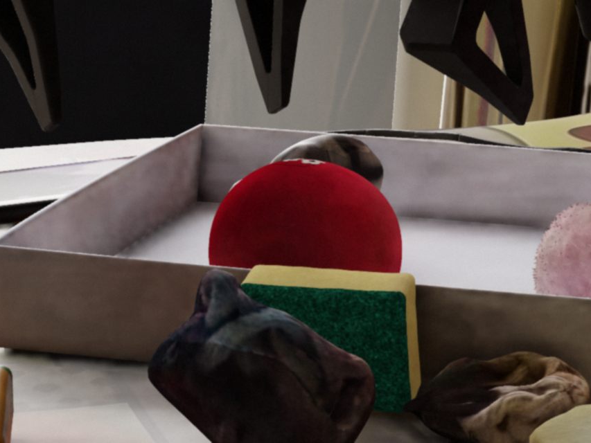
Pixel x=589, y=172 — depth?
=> 104.7 cm
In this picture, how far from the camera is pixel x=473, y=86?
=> 81.3 cm
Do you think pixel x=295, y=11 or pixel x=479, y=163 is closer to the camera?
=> Pixel x=295, y=11
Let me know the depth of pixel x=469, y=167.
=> 106.2 cm
